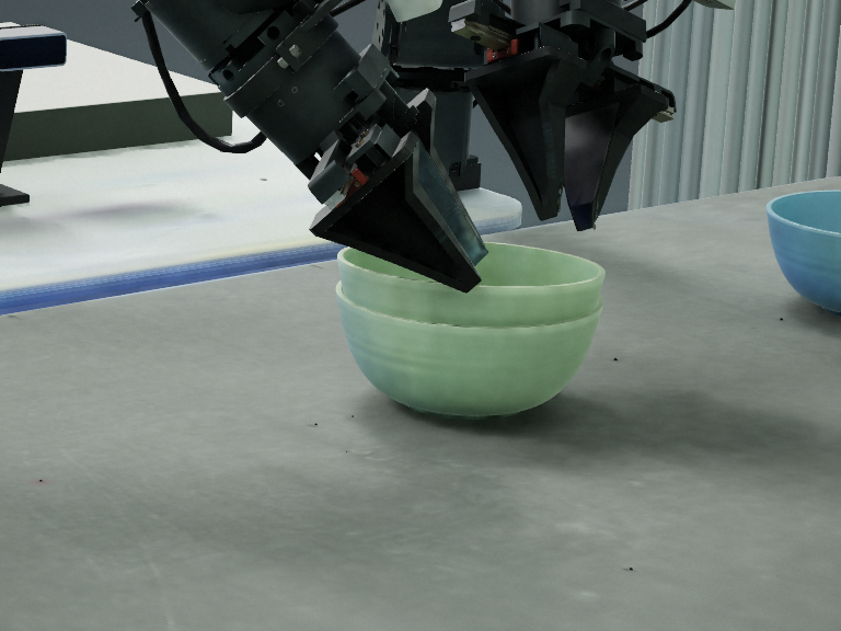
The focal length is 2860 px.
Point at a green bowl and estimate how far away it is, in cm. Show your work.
Pixel: (399, 368)
Edge pixels: (348, 347), (583, 360)
Size in the image = sqrt((583 - 348)^2 + (360 - 347)^2) = 235 px
Physical size ≈ 11.5 cm
Distance from the camera = focal length * physical size / size in the image = 2860 * 11.5 / 235 = 140.0 cm
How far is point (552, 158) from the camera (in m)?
1.438
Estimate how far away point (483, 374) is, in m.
1.370
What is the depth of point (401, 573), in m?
1.185
